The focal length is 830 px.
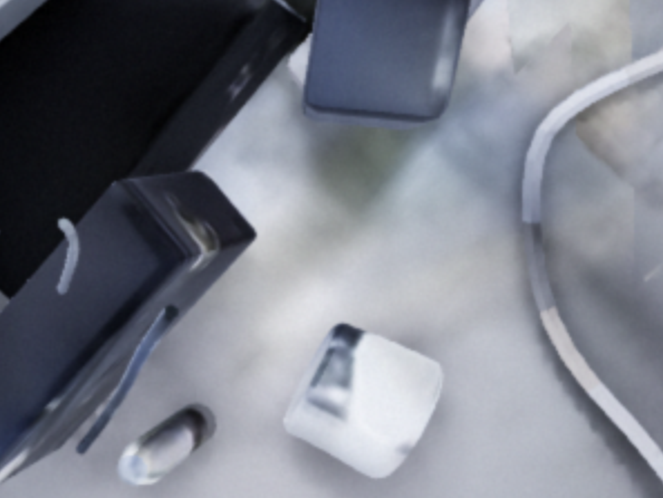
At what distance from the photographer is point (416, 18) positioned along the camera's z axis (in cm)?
27.5

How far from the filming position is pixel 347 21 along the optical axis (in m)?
0.28

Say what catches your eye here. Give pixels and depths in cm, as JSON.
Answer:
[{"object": "small cylinder", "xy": [195, 418], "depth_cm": 34.6}]

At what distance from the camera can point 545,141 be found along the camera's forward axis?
33.3 centimetres

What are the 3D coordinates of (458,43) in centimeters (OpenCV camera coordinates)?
(4.1, -6.7, 27.8)

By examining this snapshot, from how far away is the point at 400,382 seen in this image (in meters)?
0.32

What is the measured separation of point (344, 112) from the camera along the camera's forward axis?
284mm

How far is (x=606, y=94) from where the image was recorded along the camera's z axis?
0.33 m

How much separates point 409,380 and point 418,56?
12.2cm

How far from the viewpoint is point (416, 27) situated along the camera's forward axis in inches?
10.85

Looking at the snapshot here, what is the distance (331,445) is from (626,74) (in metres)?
0.18

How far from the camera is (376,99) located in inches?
10.97

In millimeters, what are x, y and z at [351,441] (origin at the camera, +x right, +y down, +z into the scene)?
(7, 73, 314)
